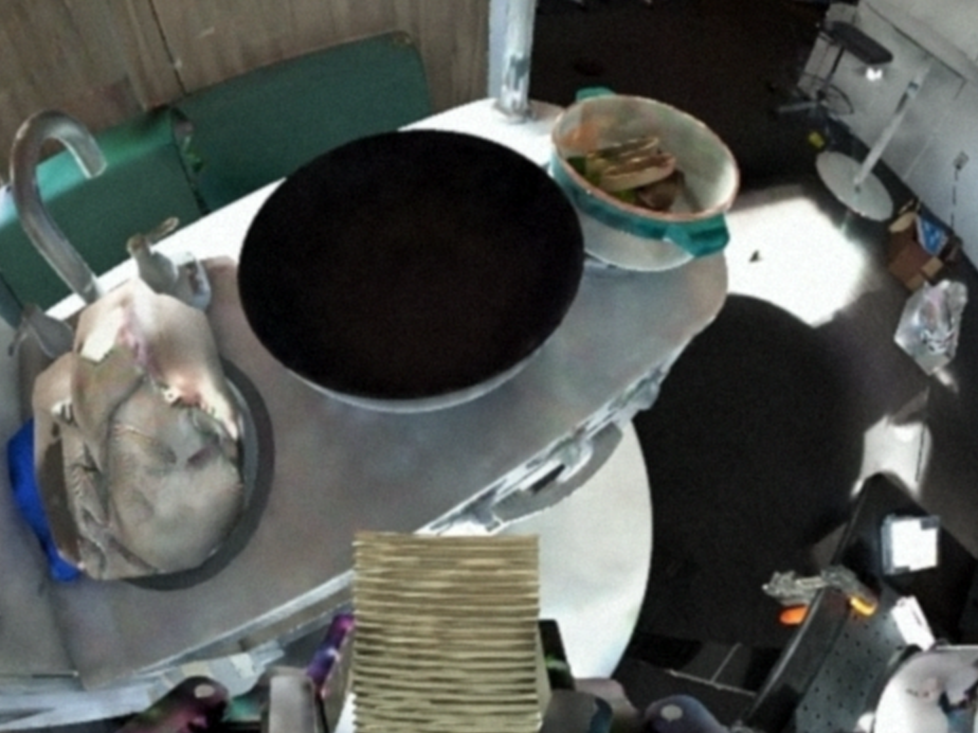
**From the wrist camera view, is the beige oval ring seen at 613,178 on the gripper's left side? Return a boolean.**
False

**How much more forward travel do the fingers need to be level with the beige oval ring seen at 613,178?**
159 mm.

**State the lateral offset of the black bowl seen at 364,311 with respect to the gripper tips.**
57 mm left.

